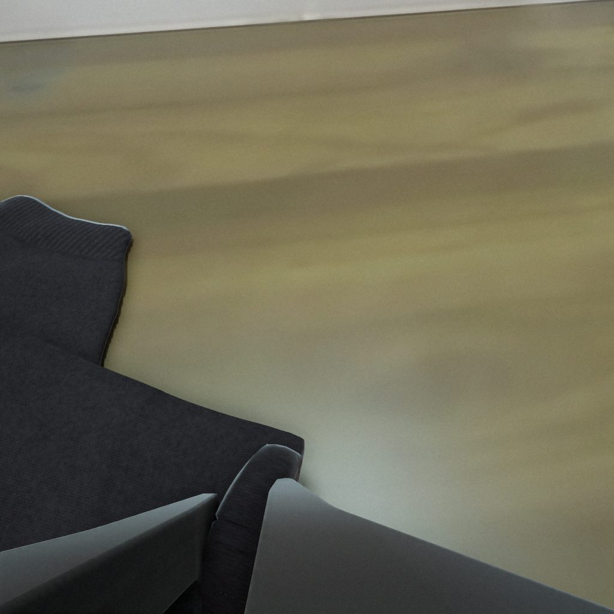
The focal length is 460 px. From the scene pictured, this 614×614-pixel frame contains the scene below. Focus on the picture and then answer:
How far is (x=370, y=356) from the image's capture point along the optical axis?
136 mm

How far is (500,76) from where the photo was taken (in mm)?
251

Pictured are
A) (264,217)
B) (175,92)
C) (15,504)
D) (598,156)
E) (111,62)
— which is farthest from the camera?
(111,62)

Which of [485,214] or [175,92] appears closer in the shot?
[485,214]

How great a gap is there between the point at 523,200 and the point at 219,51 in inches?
7.89

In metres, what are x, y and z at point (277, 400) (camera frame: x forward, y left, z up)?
(0.127, 0.008, -0.026)

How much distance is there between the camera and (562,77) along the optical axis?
0.250 metres

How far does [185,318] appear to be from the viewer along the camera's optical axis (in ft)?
0.478

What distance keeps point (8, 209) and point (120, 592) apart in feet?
0.569

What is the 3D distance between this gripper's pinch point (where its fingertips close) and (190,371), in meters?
0.062

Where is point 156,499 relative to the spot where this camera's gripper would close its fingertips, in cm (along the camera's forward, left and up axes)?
(1.1, 2.0, -0.1)

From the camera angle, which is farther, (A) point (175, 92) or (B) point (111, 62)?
(B) point (111, 62)

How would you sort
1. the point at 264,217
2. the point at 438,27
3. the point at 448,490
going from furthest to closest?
1. the point at 438,27
2. the point at 264,217
3. the point at 448,490

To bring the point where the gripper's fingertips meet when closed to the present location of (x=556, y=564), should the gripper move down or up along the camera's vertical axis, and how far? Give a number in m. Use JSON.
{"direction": "down", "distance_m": 0.019}

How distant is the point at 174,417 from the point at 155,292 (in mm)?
63

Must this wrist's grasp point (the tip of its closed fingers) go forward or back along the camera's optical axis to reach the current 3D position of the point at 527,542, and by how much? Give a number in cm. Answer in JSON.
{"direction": "forward", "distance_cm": 2.4}

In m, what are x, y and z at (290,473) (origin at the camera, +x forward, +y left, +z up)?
(0.079, 0.003, -0.029)

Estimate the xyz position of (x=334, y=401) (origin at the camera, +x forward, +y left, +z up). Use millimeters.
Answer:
(127, -8, -26)

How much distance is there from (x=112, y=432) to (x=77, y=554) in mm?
64

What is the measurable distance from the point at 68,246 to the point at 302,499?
5.60 inches

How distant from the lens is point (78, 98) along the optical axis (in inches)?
9.43

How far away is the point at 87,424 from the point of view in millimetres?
99

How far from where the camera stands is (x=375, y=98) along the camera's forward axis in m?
0.237

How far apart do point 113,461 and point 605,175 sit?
211 millimetres

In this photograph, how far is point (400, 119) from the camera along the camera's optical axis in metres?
0.223

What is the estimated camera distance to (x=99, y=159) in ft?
0.667
